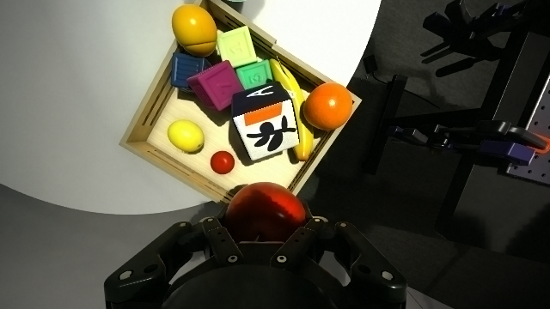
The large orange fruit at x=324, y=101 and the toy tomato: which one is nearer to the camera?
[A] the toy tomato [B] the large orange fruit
B
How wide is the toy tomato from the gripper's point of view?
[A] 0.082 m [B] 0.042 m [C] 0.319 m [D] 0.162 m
B
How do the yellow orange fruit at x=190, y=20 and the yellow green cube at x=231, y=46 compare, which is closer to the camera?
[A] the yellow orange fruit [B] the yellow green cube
A
